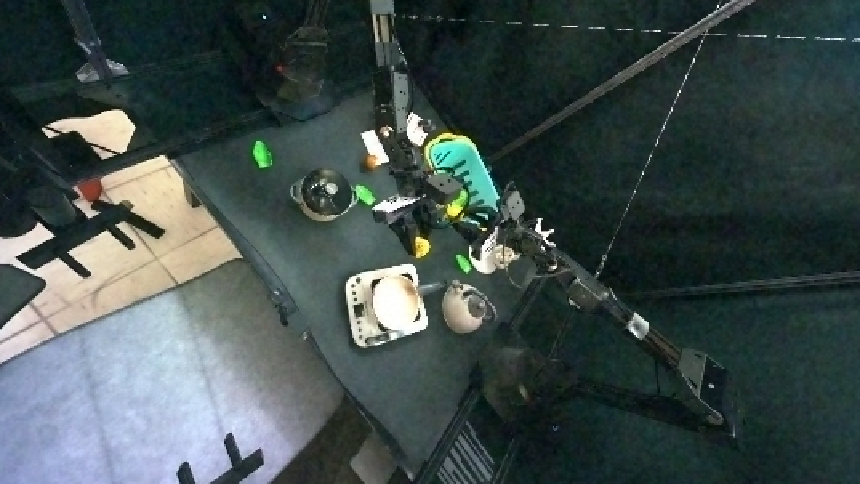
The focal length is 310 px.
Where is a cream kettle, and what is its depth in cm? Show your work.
Pixel: (455, 318)
Endpoints: (445, 290), (480, 325)
Apparent span = √((480 - 445)² + (325 - 290)²) = 49 px
Real span ≈ 12.1 cm
Depth = focal length × real span / apparent span = 310 × 12.1 / 49 = 76.6 cm
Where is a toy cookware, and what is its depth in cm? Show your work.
Pixel: (327, 201)
Endpoints: (301, 192), (352, 192)
Apparent span = 352 - 301 = 51 px
Real span ≈ 11.0 cm
Depth = focal length × real span / apparent span = 310 × 11.0 / 51 = 66.9 cm
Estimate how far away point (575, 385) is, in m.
0.66
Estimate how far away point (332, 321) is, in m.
0.66
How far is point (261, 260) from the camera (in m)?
0.63
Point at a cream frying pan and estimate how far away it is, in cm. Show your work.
Pixel: (399, 308)
Endpoints: (385, 277), (418, 307)
Apparent span = √((418 - 385)² + (307 - 277)²) = 45 px
Real span ≈ 10.5 cm
Depth = focal length × real span / apparent span = 310 × 10.5 / 45 = 72.3 cm
